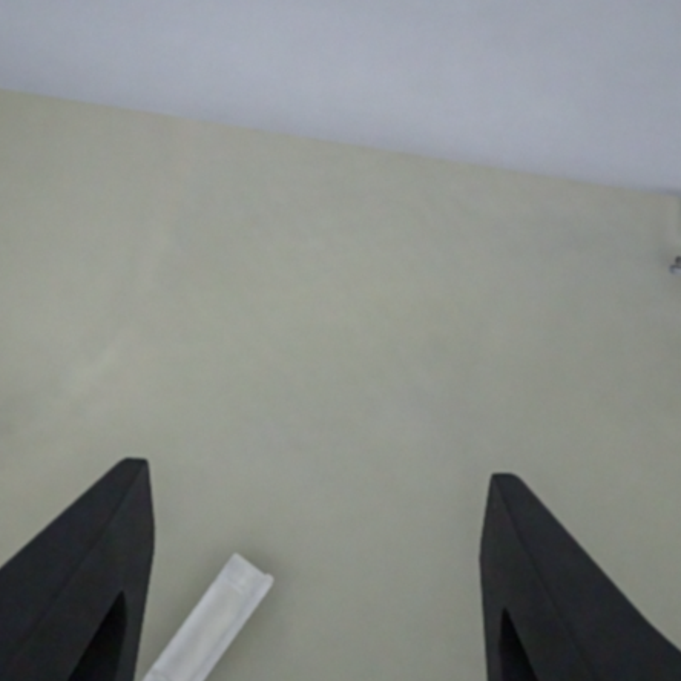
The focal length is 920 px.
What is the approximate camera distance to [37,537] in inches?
3.42

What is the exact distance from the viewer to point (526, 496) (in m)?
0.101

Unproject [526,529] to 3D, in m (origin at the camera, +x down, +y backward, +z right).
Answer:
(0.018, -0.093, 0.018)

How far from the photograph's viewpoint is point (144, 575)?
0.360ft

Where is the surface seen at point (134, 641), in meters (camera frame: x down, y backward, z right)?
(0.033, -0.106, -0.023)

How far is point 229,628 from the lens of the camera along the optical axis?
0.517 feet

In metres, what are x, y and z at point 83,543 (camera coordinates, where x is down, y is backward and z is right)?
(0.018, -0.086, -0.024)

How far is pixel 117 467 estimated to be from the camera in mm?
104

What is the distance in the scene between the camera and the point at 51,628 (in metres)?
0.077

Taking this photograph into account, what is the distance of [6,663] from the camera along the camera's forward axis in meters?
0.068

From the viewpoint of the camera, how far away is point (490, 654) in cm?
10.6

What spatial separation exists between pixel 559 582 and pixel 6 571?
0.157 feet

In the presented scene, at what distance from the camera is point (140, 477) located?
0.341 feet

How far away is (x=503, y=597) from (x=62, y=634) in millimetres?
45
